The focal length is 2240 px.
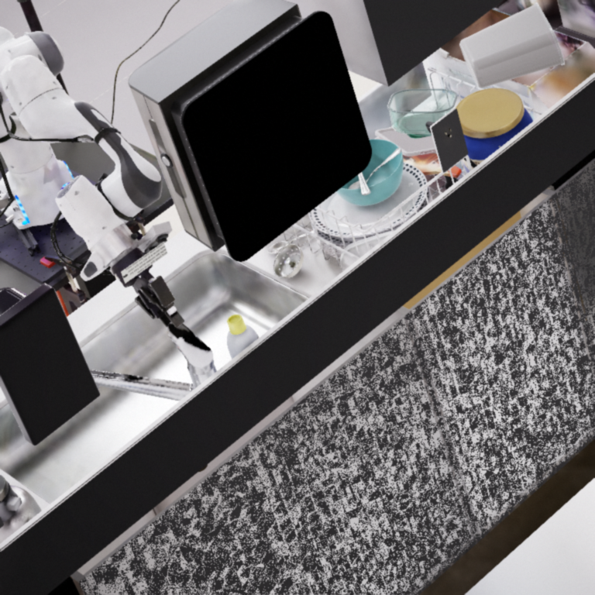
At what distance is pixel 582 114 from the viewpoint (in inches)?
190.33

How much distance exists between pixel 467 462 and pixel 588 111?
825 mm

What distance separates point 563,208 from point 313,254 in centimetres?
56.4

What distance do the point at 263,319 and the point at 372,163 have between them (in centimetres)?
42.2

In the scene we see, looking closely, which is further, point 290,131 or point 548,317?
point 548,317

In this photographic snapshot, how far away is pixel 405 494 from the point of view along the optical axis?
16.050 ft

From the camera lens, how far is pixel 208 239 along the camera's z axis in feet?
14.27

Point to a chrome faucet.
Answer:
(137, 384)

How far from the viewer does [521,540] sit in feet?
17.18

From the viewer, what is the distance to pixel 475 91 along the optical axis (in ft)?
16.72

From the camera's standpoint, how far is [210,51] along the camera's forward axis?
13.912 ft

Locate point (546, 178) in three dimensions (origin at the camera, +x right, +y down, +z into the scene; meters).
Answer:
(0.538, -0.257, 4.828)

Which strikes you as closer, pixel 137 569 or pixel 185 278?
pixel 137 569

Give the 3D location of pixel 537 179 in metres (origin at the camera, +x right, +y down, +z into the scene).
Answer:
(0.516, -0.254, 4.809)

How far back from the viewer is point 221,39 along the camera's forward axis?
4.26 meters

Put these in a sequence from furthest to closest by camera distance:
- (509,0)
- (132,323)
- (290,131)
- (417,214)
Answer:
(509,0)
(132,323)
(417,214)
(290,131)

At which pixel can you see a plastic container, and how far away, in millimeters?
[509,53], 4907 millimeters

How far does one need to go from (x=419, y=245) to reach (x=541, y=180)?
360 mm

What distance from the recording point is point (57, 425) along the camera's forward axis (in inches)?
163.69
